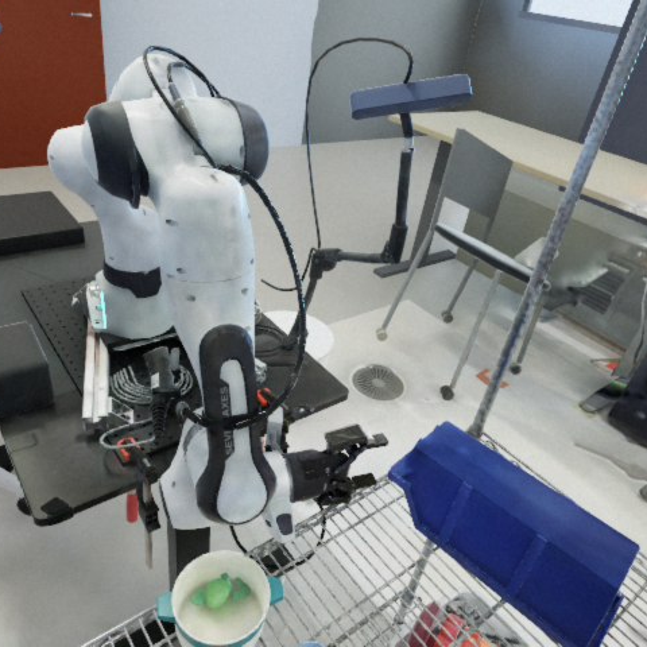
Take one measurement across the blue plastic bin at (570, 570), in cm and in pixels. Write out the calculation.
Physical size ≈ 17.6 cm
Opposite edges: (479, 580), (544, 483)
Apparent size = √((544 - 479)² + (580 - 483)²) = 117 px
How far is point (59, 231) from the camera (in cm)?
144.1
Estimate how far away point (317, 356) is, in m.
1.903
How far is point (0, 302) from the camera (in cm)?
121.9
